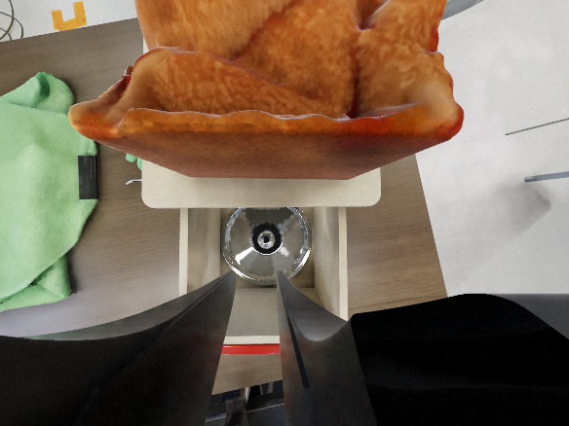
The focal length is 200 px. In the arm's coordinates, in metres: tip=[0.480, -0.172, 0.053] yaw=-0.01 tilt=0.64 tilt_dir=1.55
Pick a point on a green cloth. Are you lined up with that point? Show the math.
Green cloth: at (12, 176)
Where the gripper would land if lowered vertically: (263, 247)
Offset right in the image ≈ -0.262 m
Offset up in the image ≈ 0.074 m
Image right, in the arm's axes = (cos(yaw), sin(yaw)) = (cos(-0.01), sin(-0.01)) = (1.000, -0.010)
Image up, in the arm's axes = (-sin(yaw), cos(yaw)) = (0.010, 1.000)
Move = offset right * image right + offset up * image up = -0.262 * (1.000, -0.010) + 0.074 * (0.010, 1.000) = (-0.261, 0.077) m
New position = tip + move = (0.480, -0.172) + (-0.261, 0.077) = (0.219, -0.095) m
Distance to move = sqrt((-0.261)^2 + 0.077^2) = 0.272 m
Lined up (within 0.02 m)? 0.272 >= 0.02, so no
